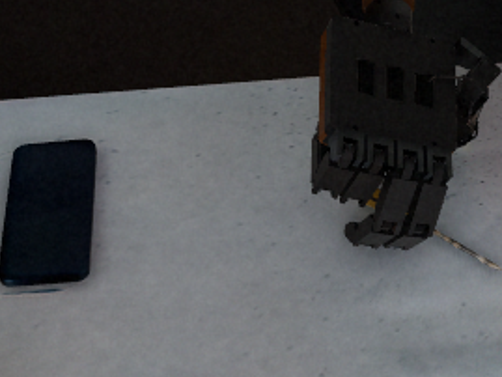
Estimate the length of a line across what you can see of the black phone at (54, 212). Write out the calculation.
Real size: about 8.7 cm
Endpoints: (5, 210), (93, 215)
Size in the image = sqrt((93 - 5)^2 + (215 - 210)^2) = 88 px
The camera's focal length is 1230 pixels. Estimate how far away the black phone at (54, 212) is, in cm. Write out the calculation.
Distance from the camera = focal length * real size / size in the image = 1230 * 8.7 / 88 = 121.6 cm
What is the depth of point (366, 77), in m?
1.140
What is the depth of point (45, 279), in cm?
119.2
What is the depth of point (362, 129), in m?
1.109
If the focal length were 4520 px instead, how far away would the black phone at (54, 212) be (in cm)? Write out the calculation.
Distance from the camera = focal length * real size / size in the image = 4520 * 8.7 / 88 = 446.9 cm
